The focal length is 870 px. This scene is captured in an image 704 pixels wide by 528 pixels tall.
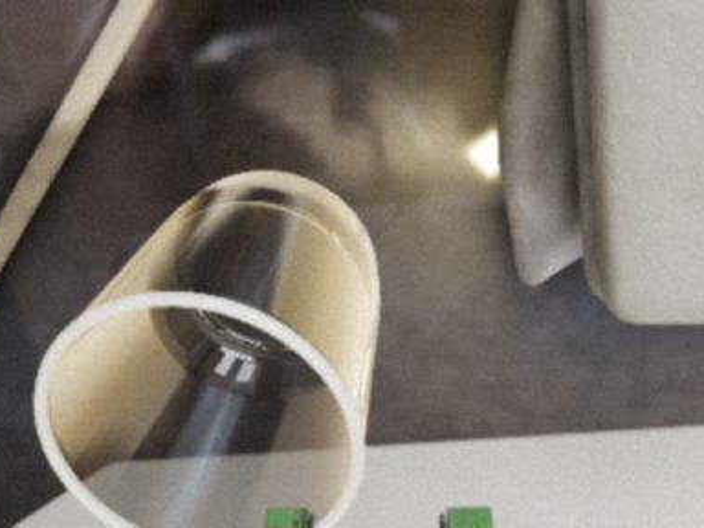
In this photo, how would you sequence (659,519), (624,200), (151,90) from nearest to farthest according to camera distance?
(624,200)
(659,519)
(151,90)

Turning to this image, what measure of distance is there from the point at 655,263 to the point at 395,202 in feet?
0.28

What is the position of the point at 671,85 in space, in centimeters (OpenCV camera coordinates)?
(6.1, -3.4, 16.7)

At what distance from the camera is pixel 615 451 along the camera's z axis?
0.862 ft

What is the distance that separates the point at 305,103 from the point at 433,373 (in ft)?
0.31

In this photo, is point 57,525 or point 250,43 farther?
point 57,525

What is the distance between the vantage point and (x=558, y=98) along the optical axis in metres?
0.20

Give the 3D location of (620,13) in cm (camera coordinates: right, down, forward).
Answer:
(5.0, -4.7, 16.2)

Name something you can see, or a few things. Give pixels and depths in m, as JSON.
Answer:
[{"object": "toothbrush", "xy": [96, 65], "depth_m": 0.238}, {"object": "clear glass", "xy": [186, 343], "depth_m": 0.258}]

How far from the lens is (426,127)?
239 mm

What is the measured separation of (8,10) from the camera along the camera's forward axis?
24.0cm

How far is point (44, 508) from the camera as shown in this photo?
0.930ft

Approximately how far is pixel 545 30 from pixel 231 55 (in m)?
0.09

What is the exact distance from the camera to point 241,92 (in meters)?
0.24

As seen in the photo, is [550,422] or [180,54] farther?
[550,422]

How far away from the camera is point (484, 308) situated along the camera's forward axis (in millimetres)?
264

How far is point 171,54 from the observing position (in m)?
0.24

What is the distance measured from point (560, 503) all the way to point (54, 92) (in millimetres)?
183
